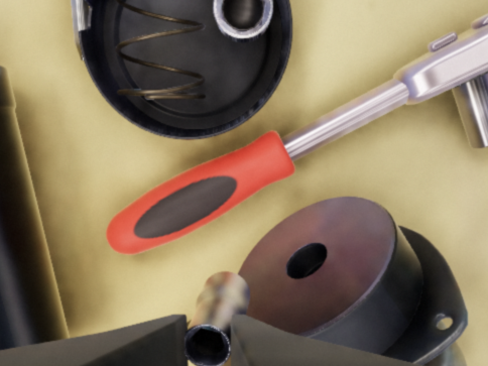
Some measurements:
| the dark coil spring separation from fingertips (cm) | 9.7 |
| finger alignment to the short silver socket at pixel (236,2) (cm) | 0.5 to the right; 7.5 up |
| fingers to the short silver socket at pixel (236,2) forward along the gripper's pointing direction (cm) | 7.4 |
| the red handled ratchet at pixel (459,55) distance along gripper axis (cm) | 6.9 |
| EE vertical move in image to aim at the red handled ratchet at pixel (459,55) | up |
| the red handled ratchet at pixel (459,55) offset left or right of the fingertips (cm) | 7.3 to the right |
